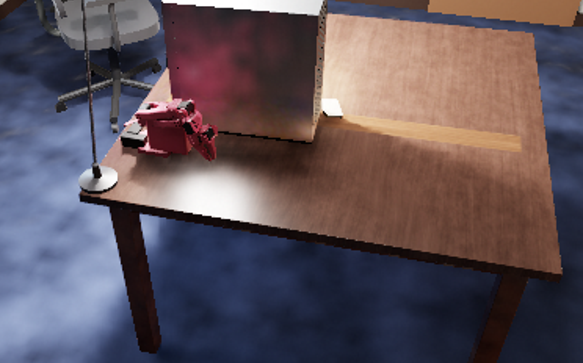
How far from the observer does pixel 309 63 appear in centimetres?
172.8

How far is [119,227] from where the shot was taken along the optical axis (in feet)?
5.999

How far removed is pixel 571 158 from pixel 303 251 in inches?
53.93

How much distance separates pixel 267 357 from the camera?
2.205 m

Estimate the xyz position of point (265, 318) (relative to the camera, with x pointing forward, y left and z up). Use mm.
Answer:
(2333, 93, -488)

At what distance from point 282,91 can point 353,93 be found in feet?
1.255

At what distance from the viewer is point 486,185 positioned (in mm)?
1768

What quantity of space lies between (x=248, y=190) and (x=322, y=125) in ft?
1.186

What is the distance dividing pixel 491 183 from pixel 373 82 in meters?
0.570

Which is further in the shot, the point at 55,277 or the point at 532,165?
the point at 55,277

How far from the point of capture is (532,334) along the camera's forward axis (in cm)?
231.6

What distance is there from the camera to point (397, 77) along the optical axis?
2.186m

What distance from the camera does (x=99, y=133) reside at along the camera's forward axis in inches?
125.21

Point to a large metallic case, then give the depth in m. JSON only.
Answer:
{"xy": [220, 24], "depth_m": 1.703}

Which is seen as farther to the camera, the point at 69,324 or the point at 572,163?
the point at 572,163

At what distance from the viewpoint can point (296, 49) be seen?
5.607ft

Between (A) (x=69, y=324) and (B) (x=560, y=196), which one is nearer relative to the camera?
(A) (x=69, y=324)

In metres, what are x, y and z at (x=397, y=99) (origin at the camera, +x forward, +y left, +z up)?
(2.084, -0.326, 0.255)
